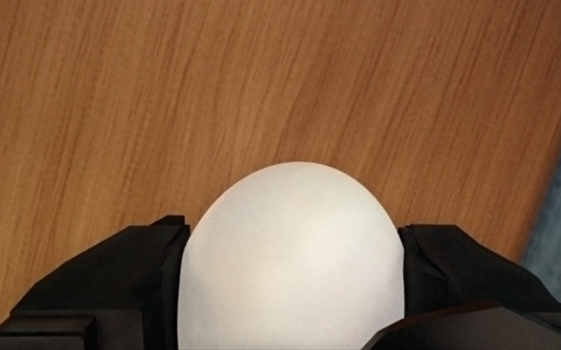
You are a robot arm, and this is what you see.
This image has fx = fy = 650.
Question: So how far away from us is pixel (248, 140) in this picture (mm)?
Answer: Around 174mm.

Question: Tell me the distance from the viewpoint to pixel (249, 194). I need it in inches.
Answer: Maybe 4.3in.

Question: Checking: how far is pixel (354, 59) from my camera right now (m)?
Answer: The depth is 0.175m.

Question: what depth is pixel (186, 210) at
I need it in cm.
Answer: I'd say 17.5cm.

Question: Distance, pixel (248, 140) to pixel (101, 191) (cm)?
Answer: Best guess: 4.1cm.

